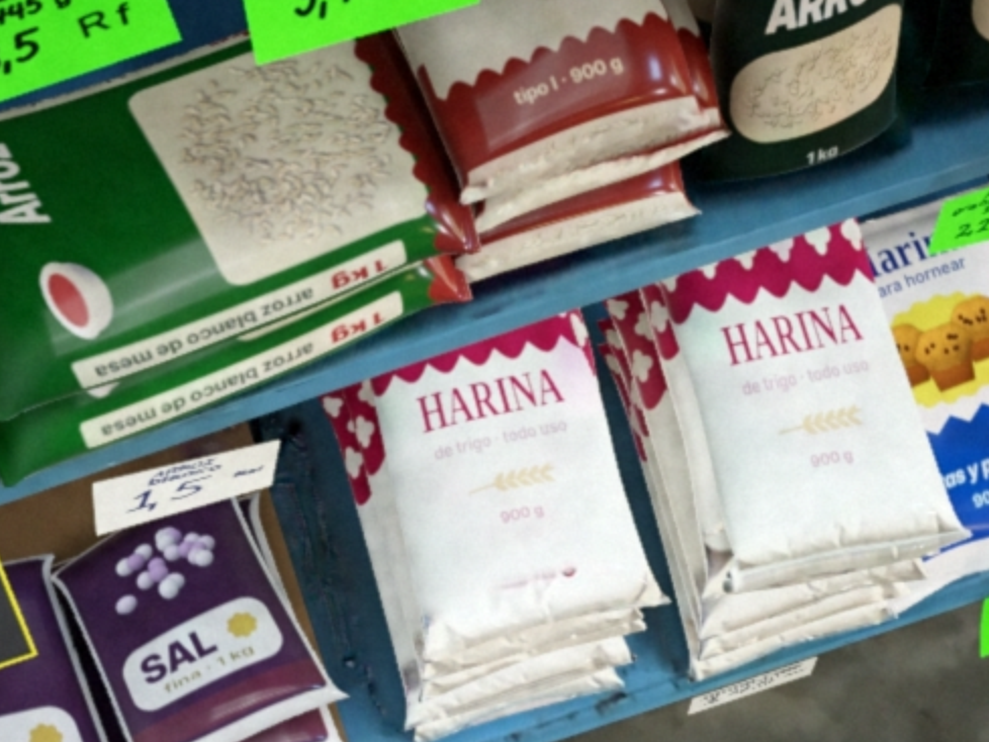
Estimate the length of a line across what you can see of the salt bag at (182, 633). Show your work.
Actual span ≈ 12.0 cm
Edge pixels: (99, 669), (280, 592)
Span in pixels = √((280 - 99)² + (669 - 592)²) = 197 px
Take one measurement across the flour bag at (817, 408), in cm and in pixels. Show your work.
Actual span ≈ 12.5 cm
Edge pixels: (708, 444), (907, 379)
Span in pixels = √((907 - 708)² + (444 - 379)²) = 209 px
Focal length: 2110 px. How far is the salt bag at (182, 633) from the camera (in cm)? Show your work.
Depth = focal length × actual span / span in pixels = 2110 × 12.0 / 197 = 128.5 cm
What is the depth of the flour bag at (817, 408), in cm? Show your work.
Depth = focal length × actual span / span in pixels = 2110 × 12.5 / 209 = 126.2 cm
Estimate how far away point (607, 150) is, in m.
0.941
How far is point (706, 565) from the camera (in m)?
1.238
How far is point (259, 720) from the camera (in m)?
1.269
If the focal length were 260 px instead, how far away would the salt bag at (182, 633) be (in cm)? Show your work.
Depth = focal length × actual span / span in pixels = 260 × 12.0 / 197 = 15.8 cm
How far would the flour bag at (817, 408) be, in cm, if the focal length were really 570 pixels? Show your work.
Depth = focal length × actual span / span in pixels = 570 × 12.5 / 209 = 34.1 cm
